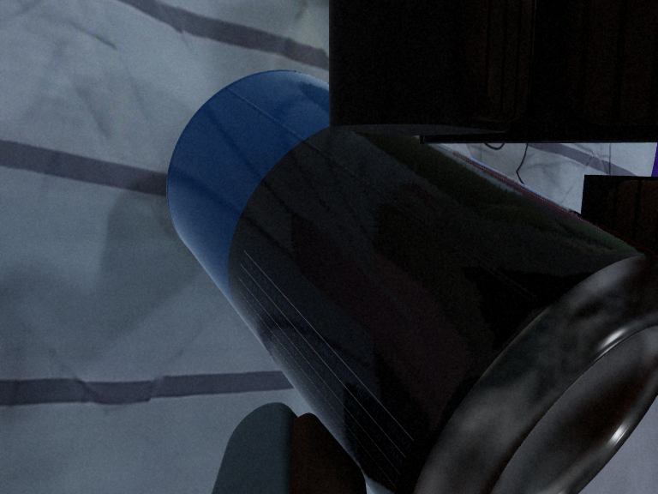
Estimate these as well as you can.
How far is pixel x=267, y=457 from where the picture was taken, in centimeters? About 8.3 cm.
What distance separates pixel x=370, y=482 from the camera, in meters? About 0.095 m.
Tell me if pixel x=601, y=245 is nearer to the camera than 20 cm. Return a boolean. True
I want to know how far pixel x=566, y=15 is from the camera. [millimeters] About 62 mm.
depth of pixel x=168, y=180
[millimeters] About 154 mm.
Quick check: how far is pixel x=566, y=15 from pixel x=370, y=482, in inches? About 3.0 in.
